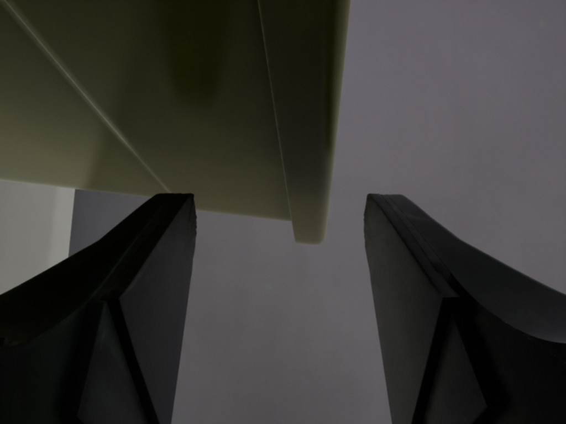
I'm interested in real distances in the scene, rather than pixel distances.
dist pixel <437, 418> to pixel <361, 418>	12.4 inches.
direct distance pixel <396, 272>–pixel <284, 306>	12.0 inches.
pixel <284, 306> camera range	16.6 inches.
3D dist pixel <250, 132> to pixel <129, 406>	2.4 inches.
farther item, pixel <420, 26> vs pixel <361, 418>	Pixel <420, 26>.
pixel <396, 272> observed depth	4.7 inches.
deeper object, pixel <250, 132> vs pixel <129, 406>	Pixel <250, 132>.
